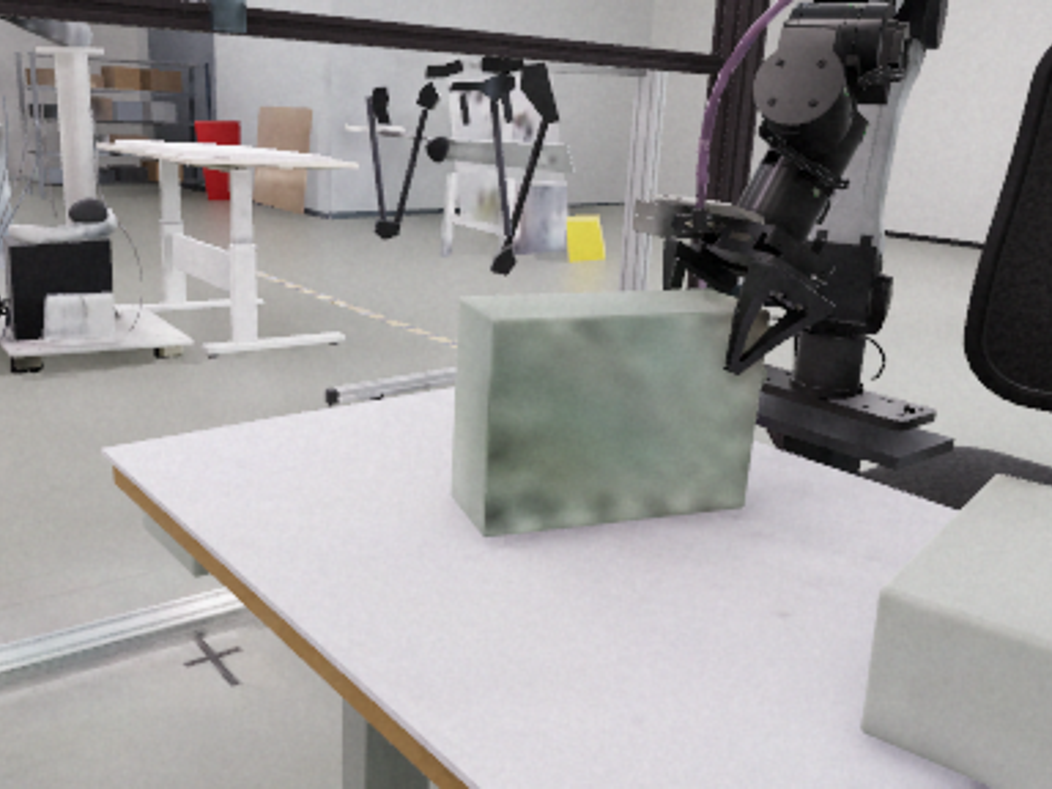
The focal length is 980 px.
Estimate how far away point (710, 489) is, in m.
0.725
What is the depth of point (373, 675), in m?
0.507
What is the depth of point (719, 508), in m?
0.733
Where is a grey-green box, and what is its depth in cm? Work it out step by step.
Location: (573, 456)
Edge pixels: (455, 416), (758, 407)
Size in pixels = sqrt((758 - 455)^2 + (416 - 407)^2) = 303 px
Real size: about 22.2 cm
Distance = focal length * real size / size in pixels = 980 * 22.2 / 303 = 71.8 cm
